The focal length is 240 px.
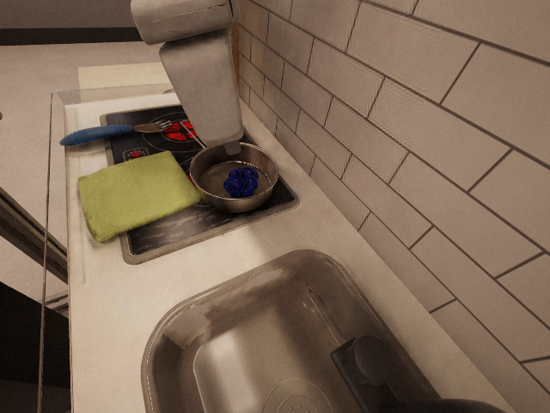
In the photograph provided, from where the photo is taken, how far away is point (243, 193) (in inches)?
10.15

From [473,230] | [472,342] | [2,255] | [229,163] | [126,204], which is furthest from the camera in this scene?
[2,255]

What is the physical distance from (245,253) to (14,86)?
78.82 inches

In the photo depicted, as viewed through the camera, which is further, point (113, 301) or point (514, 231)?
point (113, 301)

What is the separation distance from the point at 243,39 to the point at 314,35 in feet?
0.606

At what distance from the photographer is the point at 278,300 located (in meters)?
0.265

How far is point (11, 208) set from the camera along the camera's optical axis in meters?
0.415

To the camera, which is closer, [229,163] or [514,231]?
[514,231]

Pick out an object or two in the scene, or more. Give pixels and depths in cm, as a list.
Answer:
- fork (125,129): 33.1 cm
- green cloth (113,199): 25.5 cm

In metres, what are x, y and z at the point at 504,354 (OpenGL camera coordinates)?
(0.168, -0.108, -0.174)

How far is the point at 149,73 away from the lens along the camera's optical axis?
5.482 feet

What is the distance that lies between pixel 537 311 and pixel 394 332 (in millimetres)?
95

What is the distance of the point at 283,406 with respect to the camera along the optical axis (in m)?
0.207

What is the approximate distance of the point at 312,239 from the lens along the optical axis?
26.1 cm

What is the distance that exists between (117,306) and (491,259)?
284 millimetres

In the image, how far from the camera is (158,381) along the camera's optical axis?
16.9cm

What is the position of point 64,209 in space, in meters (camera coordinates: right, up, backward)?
(-0.772, -0.011, -0.872)

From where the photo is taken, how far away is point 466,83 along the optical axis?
0.479ft
